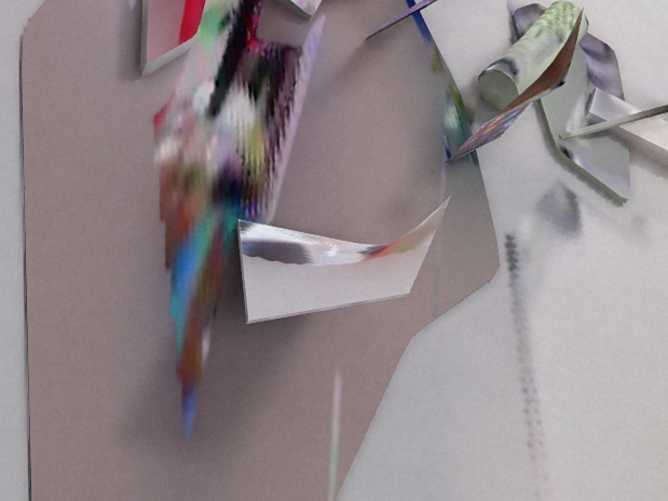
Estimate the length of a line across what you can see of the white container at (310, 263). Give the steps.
True span ≈ 17.2 cm
Edges: (241, 271), (427, 250)
Span in the image = √((427 - 241)² + (271 - 250)²) = 187 px
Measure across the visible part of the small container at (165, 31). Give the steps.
True span ≈ 6.1 cm
Edges: (142, 13), (201, 15)
Span in the image = √((201 - 142)² + (15 - 13)²) = 59 px
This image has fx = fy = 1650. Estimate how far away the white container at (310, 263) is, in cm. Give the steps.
Distance = focal length · true span / span in the image = 1650 · 17.2 / 187 = 151.8 cm
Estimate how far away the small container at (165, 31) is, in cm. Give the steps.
Distance = focal length · true span / span in the image = 1650 · 6.1 / 59 = 170.6 cm
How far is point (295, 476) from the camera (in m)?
1.495
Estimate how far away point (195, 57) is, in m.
1.705
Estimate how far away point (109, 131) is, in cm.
162.9
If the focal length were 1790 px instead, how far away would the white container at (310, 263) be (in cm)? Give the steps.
Distance = focal length · true span / span in the image = 1790 · 17.2 / 187 = 164.6 cm
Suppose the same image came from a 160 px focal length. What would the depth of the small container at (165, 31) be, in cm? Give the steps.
Distance = focal length · true span / span in the image = 160 · 6.1 / 59 = 16.5 cm
